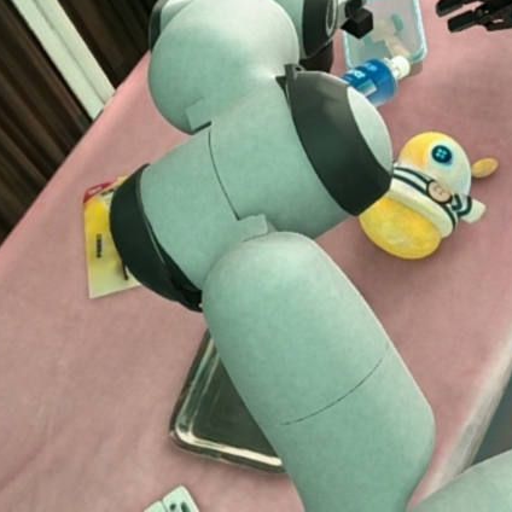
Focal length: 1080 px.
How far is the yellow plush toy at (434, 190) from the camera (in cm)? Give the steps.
Real size ≈ 15.8 cm
Opposite edges: (396, 255), (461, 148)
Size in the image = √((461 - 396)² + (255 - 148)²) = 125 px
Distance = focal length · real size / size in the image = 1080 · 15.8 / 125 = 136.5 cm
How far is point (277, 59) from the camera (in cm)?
83.6
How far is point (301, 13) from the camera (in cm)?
109.5
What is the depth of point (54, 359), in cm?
142.4
